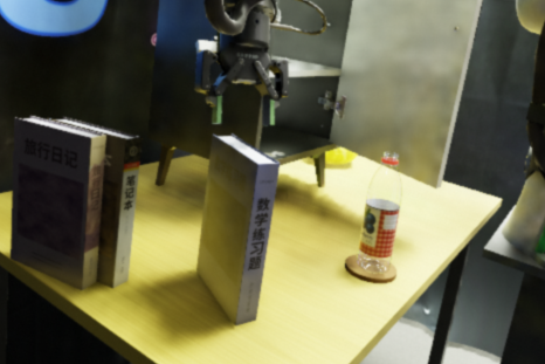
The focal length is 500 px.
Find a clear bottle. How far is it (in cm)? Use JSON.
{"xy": [386, 206], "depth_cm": 88.7}
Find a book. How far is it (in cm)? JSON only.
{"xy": [229, 260], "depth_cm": 73.8}
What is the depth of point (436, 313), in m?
2.106
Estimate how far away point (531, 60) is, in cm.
192.6
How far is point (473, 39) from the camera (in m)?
1.005
